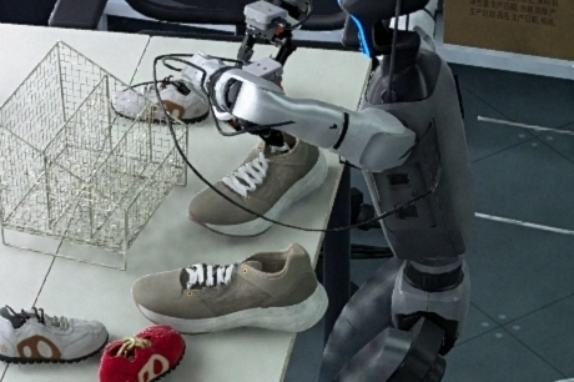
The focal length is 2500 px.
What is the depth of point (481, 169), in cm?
547.6
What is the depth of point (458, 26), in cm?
538.5
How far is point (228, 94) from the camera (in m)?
3.62
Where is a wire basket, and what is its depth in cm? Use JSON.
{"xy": [137, 176], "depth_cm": 400.7}
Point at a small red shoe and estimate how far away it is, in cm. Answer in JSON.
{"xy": [144, 363], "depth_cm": 359.1}
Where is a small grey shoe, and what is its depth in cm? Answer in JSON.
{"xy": [11, 336], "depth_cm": 365.7}
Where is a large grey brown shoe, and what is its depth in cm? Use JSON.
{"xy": [211, 306], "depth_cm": 369.9}
